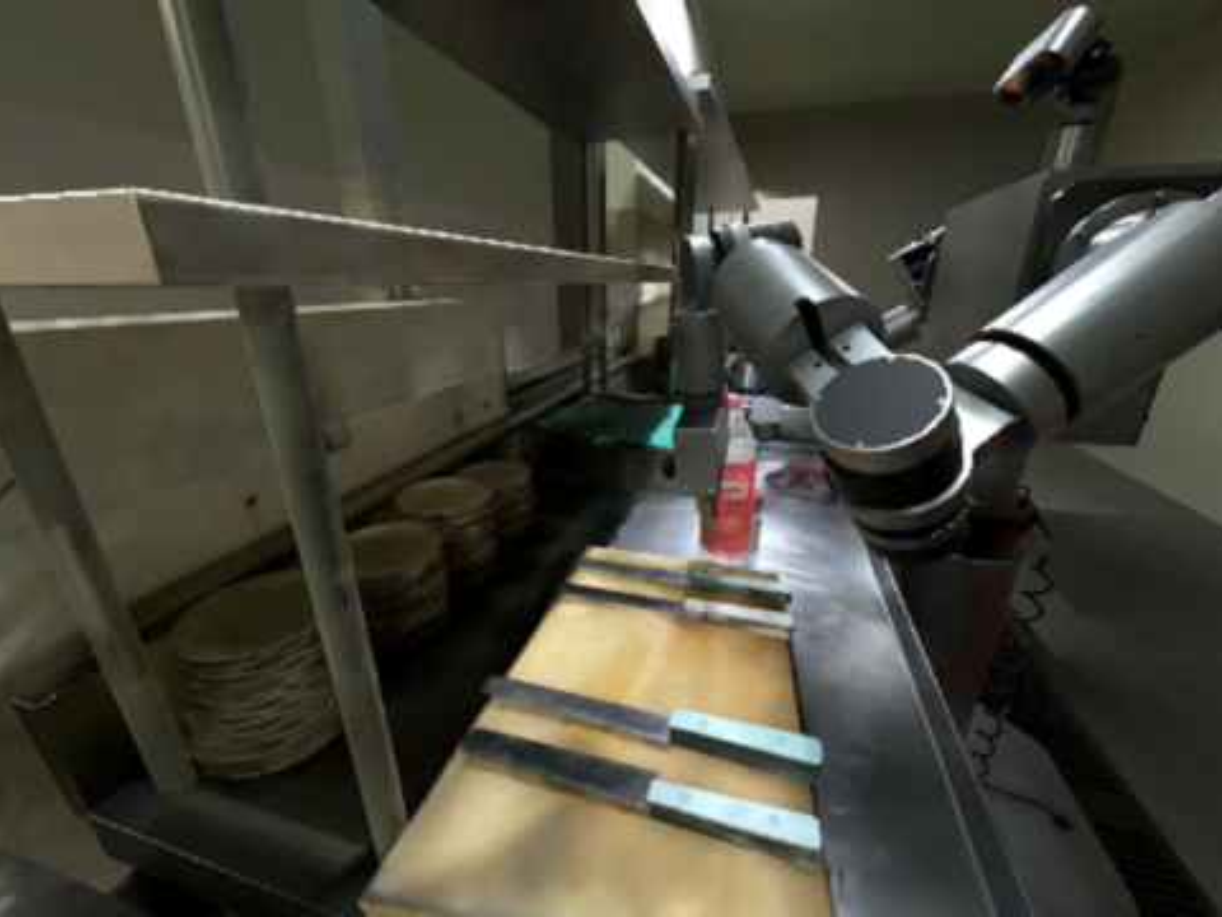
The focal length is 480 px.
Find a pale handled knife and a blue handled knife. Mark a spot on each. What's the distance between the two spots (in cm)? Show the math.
Pale handled knife: pixel (731, 589), depth: about 62.7 cm
Blue handled knife: pixel (701, 813), depth: about 35.3 cm
Difference in the image plane: about 12.1 cm
Depth difference = 62.7 - 35.3 = 27.4 cm
Total distance = sqrt(difference in the image plane^2 + depth difference^2) = sqrt(12.1^2 + 27.4^2) = 30.0 cm
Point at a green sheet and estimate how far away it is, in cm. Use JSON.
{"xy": [596, 419], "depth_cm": 116.9}
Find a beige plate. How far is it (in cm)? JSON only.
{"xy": [286, 597], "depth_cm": 49.9}
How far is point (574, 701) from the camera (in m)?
0.459
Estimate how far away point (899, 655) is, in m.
0.600
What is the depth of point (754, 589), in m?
0.616
